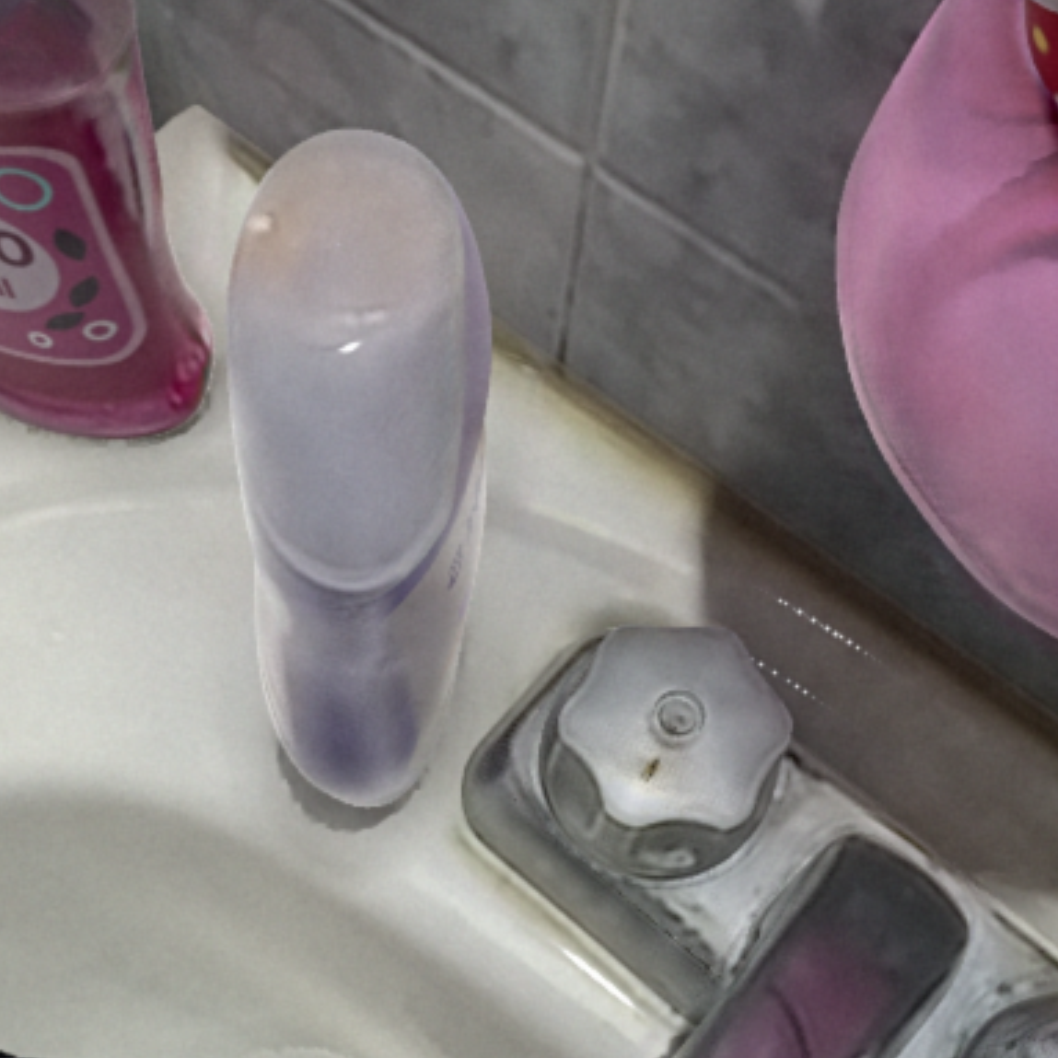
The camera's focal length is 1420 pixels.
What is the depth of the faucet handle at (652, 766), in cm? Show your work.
True size: about 5.1 cm
Edge pixels: (581, 853), (747, 652)
Size in pixels = sqrt((747 - 581)^2 + (853 - 652)^2) = 261 px
Depth = focal length * true size / size in pixels = 1420 * 5.1 / 261 = 27.7 cm
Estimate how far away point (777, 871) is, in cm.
28.8
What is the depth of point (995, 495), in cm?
18.2
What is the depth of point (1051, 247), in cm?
15.8
